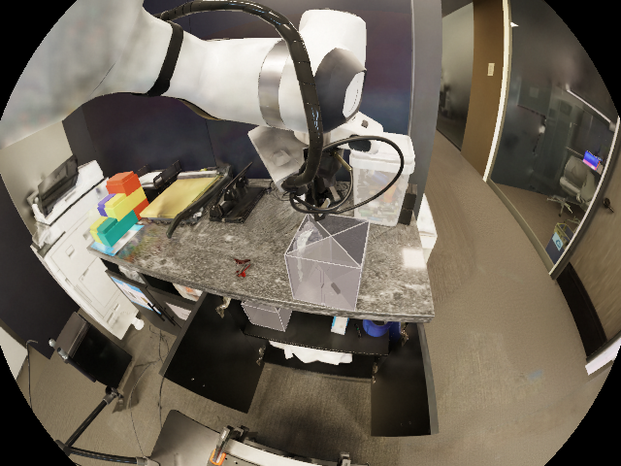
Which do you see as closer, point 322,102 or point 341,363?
point 322,102

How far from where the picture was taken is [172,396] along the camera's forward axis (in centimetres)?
95.5

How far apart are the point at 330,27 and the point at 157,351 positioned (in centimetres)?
181.1

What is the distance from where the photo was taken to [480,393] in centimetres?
83.4

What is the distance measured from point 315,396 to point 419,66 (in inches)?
62.23

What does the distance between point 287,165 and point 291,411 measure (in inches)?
48.68

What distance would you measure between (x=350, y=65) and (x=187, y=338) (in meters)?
0.661

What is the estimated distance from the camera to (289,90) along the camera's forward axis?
0.498 feet

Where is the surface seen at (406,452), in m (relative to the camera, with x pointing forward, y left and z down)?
(0.690, -0.484, 1.113)

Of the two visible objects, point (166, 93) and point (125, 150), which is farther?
point (125, 150)

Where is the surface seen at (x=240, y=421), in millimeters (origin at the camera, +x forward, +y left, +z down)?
(888, 379, 1018)

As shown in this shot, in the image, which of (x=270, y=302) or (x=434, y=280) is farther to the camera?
(x=434, y=280)

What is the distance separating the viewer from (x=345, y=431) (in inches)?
33.07

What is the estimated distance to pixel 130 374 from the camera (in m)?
1.013

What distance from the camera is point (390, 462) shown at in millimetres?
664

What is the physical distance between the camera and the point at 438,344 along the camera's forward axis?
3.793 ft

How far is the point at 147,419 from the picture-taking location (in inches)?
31.31

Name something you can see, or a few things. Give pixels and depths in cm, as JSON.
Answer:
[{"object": "open cabinet door", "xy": [205, 361], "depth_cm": 57.6}, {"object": "bin door", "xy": [179, 306], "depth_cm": 78.1}, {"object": "orange-red toy brick", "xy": [120, 181], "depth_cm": 74.3}, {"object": "colorful toy building blocks", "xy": [107, 230], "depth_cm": 69.8}]
